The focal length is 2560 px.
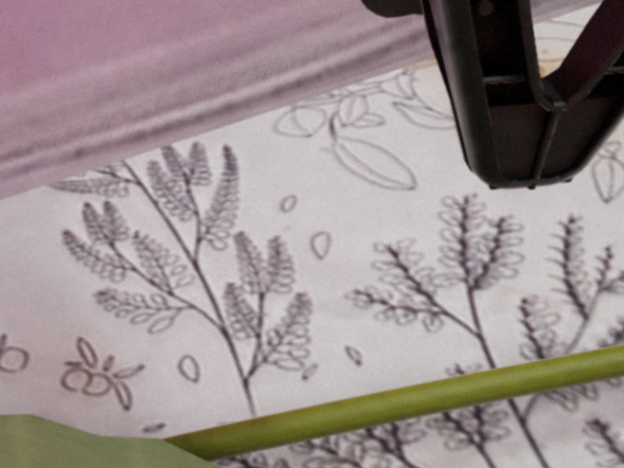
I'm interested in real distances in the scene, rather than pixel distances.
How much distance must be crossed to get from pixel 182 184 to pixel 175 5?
85 millimetres

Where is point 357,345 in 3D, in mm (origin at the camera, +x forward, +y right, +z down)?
(425, 8, 19)

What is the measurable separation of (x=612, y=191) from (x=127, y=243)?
86mm

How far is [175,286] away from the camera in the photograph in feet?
1.444

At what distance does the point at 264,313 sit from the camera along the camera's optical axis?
433 mm

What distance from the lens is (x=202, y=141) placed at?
0.471 metres

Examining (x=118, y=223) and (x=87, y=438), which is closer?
(x=87, y=438)

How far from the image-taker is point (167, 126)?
55.5cm

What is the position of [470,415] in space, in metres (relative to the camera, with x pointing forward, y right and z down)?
(0.410, 0.025, 0.029)

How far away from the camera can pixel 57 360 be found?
42.8 centimetres

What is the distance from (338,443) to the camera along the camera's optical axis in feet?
1.338

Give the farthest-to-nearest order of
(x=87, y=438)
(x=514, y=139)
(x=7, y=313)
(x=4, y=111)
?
(x=4, y=111), (x=7, y=313), (x=87, y=438), (x=514, y=139)

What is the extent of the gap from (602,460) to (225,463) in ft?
0.195

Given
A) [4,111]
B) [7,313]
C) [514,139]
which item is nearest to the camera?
[514,139]

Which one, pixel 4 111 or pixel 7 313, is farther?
pixel 4 111

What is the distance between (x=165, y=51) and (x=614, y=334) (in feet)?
0.510

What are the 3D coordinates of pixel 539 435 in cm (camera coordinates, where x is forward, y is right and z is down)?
(40.5, 3.6, 3.2)

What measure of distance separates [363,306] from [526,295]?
0.027 m

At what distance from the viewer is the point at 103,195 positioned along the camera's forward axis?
0.461 metres

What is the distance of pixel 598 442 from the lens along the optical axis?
1.323ft

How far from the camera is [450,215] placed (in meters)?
0.449

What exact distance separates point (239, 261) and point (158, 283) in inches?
0.58
